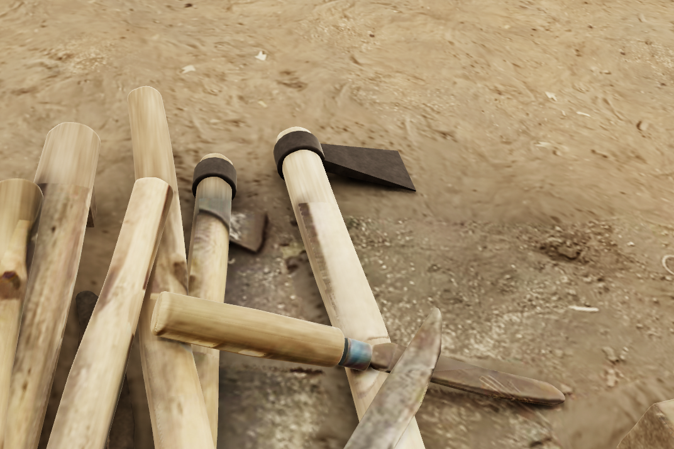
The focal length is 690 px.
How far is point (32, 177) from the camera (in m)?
0.738
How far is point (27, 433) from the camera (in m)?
0.469
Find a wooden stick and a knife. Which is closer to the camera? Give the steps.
Wooden stick: pixel (90, 388), depth ≈ 46.1 cm
Knife: pixel (316, 346), depth ≈ 52.0 cm
Comparison: 46.1 < 52.0
Closer: wooden stick
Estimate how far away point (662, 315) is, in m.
0.694
